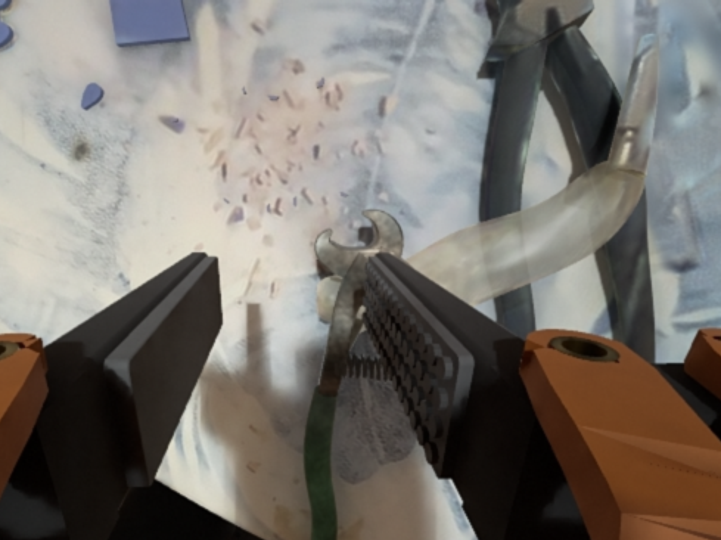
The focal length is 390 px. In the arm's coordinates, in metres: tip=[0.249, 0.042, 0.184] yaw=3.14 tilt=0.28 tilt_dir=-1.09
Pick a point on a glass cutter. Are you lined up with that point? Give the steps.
Glass cutter: pixel (531, 253)
Where the gripper would land: (314, 281)
Offset right in the picture: about 0.089 m
Offset up in the picture: about 0.012 m
Picture right, in the arm's axes = (cos(yaw), sin(yaw)) = (cos(3.14), sin(3.14)) = (-1.000, 0.002)
Picture up, in the arm's axes = (-sin(yaw), cos(yaw)) = (-0.002, -1.000)
Move = offset right * picture right + offset up * picture up = 0.089 * (-1.000, 0.002) + 0.012 * (-0.002, -1.000) = (-0.089, -0.012) m
New position = tip + move = (0.249, 0.042) + (-0.089, -0.012) = (0.160, 0.030) m
Distance to move = sqrt((-0.089)^2 + (-0.012)^2) = 0.090 m
Lined up (within 0.02 m)? 0.090 >= 0.02, so no
